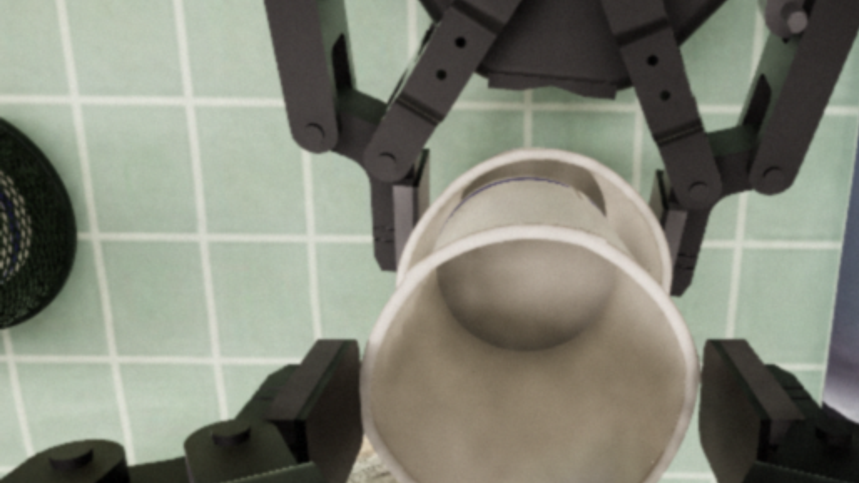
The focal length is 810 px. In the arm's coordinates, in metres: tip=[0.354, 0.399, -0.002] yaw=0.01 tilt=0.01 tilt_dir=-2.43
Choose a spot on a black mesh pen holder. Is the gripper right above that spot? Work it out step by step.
Black mesh pen holder: pixel (60, 241)
Where the gripper would land: (532, 273)
Offset right in the image ≈ -0.166 m
Offset up in the image ≈ -0.005 m, after correcting for the viewing angle (in raw pixels, the point is above the landing spot)
Image right, in the arm's axes = (cos(yaw), sin(yaw)) = (cos(0.01), sin(0.01)) = (1.000, 0.010)
Image up, in the arm's axes = (-sin(yaw), cos(yaw)) = (-0.010, 1.000)
Move = offset right × image right + offset up × image up = -0.166 × (1.000, 0.010) + (-0.005) × (-0.010, 1.000) = (-0.166, -0.007) m
New position = tip + move = (0.354, 0.399) + (-0.166, -0.007) = (0.188, 0.392) m
Length of the move = √((-0.166)² + (-0.007)²) = 0.166 m
Lined up (within 0.02 m)? 0.166 ≥ 0.02, so no
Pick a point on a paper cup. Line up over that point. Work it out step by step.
Paper cup: pixel (619, 376)
Where the gripper would land: (532, 273)
Offset right in the image ≈ 0.021 m
Offset up in the image ≈ -0.015 m
Image right, in the arm's axes = (cos(yaw), sin(yaw)) = (cos(0.01), sin(0.01)) = (1.000, 0.010)
Image up, in the arm's axes = (-sin(yaw), cos(yaw)) = (-0.010, 1.000)
Move = offset right × image right + offset up × image up = 0.021 × (1.000, 0.010) + (-0.015) × (-0.010, 1.000) = (0.021, -0.015) m
New position = tip + move = (0.354, 0.399) + (0.021, -0.015) = (0.375, 0.384) m
Length of the move = √(0.021² + (-0.015)²) = 0.026 m
Lined up already (within 0.02 m)? 0.026 ≥ 0.02, so no
